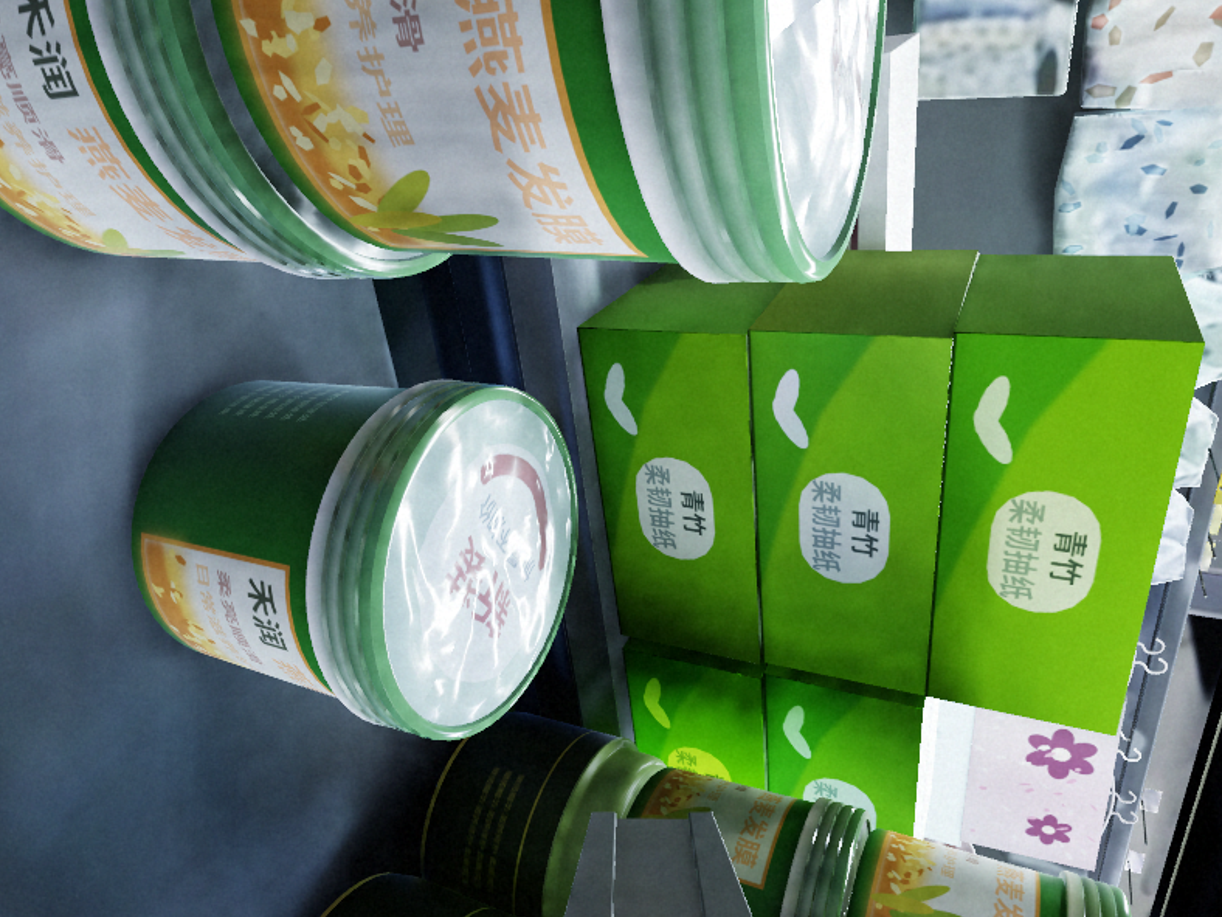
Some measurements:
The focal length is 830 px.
What width must the gripper clear to close on the green tissue box located at (883, 452)?
=> 82 mm.
What depth would a depth sensor at the camera report for the green tissue box located at (883, 452)?
=> 358 mm.
What's the span of the green tissue box located at (883, 452) along its longest direction?
=> 215 mm.
